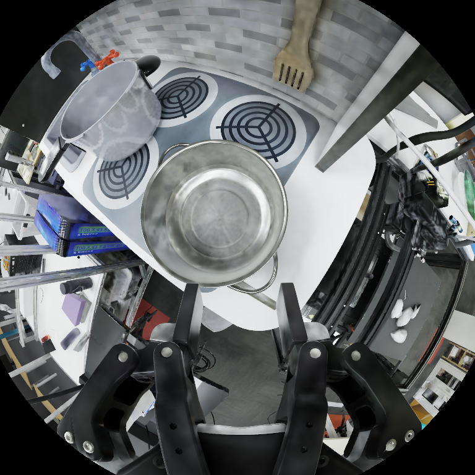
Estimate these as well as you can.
jaw tip to the grey pot @ [115, 123] distance	196 millimeters
remaining end effector advance to the silver pot @ [231, 218]	100 millimeters
L/R of the wooden spatula w.r.t. gripper	Right
end effector to the wooden spatula axial	108 millimeters
